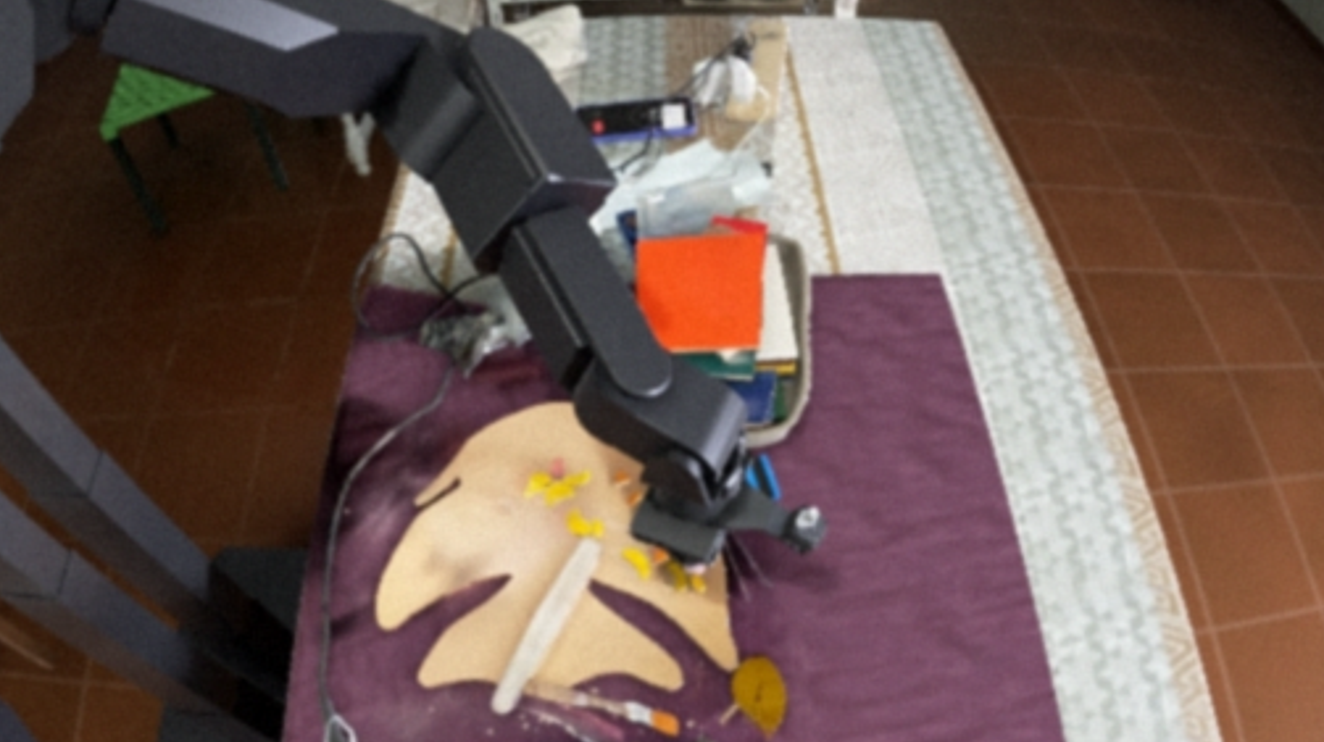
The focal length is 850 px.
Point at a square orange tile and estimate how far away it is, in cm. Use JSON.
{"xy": [719, 272], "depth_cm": 86.9}
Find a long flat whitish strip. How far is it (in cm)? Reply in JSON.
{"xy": [509, 695], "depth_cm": 67.8}
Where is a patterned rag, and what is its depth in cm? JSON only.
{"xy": [504, 314], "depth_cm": 87.9}
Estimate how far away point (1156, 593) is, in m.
0.747
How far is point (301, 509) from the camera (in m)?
1.610
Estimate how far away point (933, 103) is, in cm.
117.3
